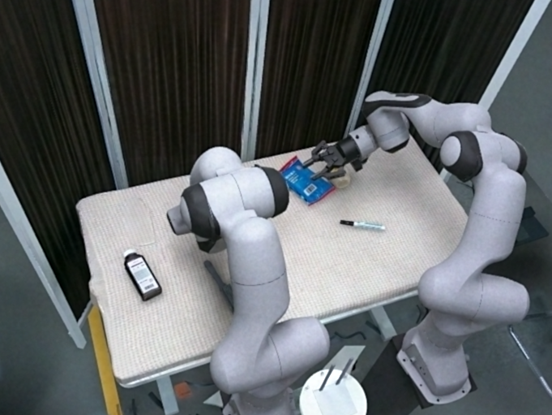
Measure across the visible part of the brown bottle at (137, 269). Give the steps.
True span ≈ 15.0 cm
Endpoints: (129, 253), (153, 298)
Apparent span = √((153 - 129)² + (298 - 253)²) = 51 px
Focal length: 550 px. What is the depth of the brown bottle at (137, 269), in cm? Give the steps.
Depth = focal length × true span / apparent span = 550 × 15.0 / 51 = 161.8 cm
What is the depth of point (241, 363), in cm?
105.9
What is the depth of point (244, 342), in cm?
105.6
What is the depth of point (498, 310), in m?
1.231
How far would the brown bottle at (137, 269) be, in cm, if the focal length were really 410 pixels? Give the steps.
Depth = focal length × true span / apparent span = 410 × 15.0 / 51 = 120.6 cm
